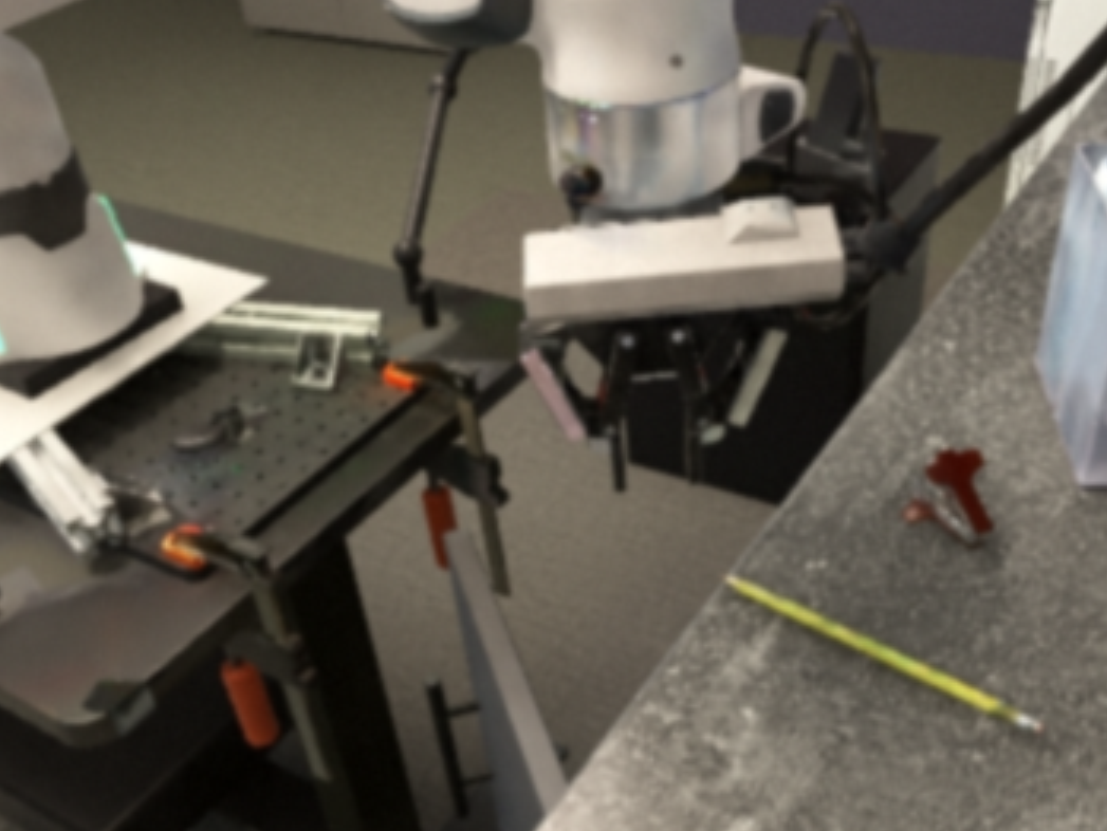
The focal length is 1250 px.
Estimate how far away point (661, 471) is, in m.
2.221
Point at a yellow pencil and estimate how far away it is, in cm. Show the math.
Pixel: (937, 677)
Opposite edges: (720, 574), (1040, 729)
Apparent size = √((1040 − 720)² + (729 − 574)²) = 356 px
Real size ≈ 19.2 cm
Depth = focal length × real size / apparent size = 1250 × 19.2 / 356 = 67.4 cm
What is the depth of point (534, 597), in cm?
201.7
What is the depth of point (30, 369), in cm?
104.3
